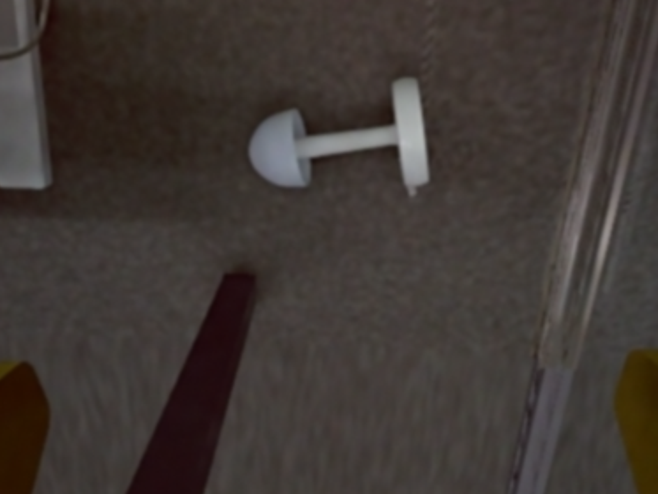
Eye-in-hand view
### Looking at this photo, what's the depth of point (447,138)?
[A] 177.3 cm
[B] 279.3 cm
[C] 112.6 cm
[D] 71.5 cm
D

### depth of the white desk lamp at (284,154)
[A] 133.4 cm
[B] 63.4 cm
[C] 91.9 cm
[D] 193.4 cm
B

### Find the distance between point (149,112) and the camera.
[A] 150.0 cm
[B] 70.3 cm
B

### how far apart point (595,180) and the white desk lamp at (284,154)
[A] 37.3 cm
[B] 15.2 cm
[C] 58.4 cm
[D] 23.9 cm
A

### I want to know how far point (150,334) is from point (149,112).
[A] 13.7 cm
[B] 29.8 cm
B

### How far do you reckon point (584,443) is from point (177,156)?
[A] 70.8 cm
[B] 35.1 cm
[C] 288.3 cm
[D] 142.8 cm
A

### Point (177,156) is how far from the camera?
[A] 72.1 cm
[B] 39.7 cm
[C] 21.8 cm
A

